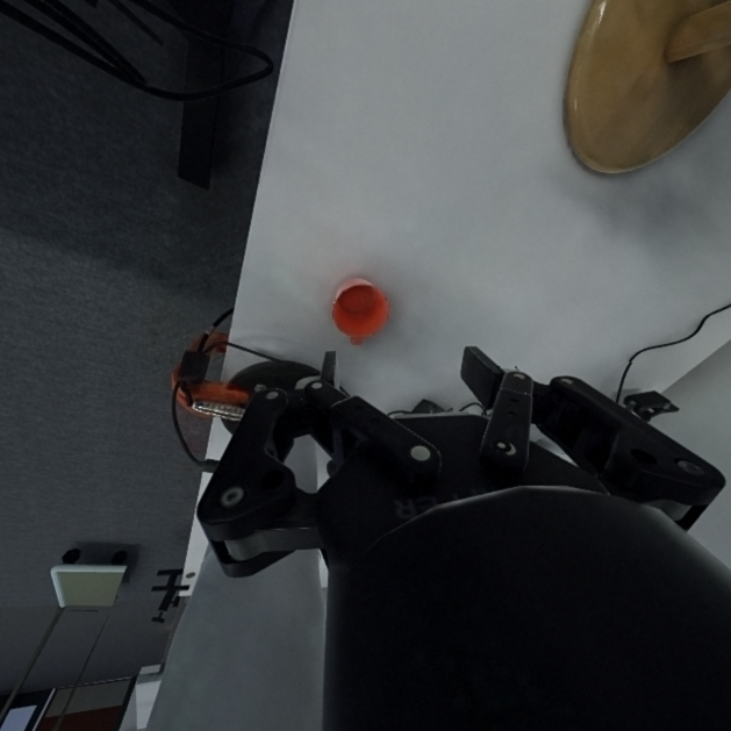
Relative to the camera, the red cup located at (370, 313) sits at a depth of 12.1in.
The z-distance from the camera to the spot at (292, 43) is 7.4in.
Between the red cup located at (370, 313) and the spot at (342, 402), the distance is 8.8in.
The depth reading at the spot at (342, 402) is 3.8in.
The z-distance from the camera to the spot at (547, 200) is 10.9in.
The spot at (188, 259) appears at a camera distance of 35.5in.
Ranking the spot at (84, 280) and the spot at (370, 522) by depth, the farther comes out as the spot at (84, 280).
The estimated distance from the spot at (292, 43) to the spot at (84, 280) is 44.4in.
